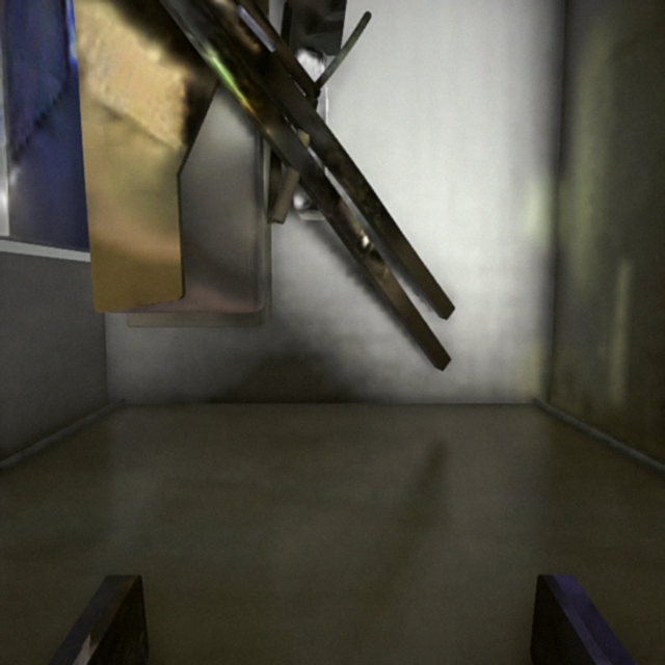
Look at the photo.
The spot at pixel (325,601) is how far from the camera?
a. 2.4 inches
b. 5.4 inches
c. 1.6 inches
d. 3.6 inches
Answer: b.
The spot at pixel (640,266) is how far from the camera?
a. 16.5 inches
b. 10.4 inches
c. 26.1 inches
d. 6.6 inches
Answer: b.
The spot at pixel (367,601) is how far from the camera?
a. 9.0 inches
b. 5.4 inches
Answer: b.
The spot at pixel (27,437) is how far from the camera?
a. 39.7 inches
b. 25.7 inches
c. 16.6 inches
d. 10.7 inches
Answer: d.
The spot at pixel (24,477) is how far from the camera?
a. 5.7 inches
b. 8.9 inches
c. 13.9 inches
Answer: b.
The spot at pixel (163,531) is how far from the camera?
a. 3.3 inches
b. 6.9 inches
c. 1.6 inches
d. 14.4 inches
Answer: b.
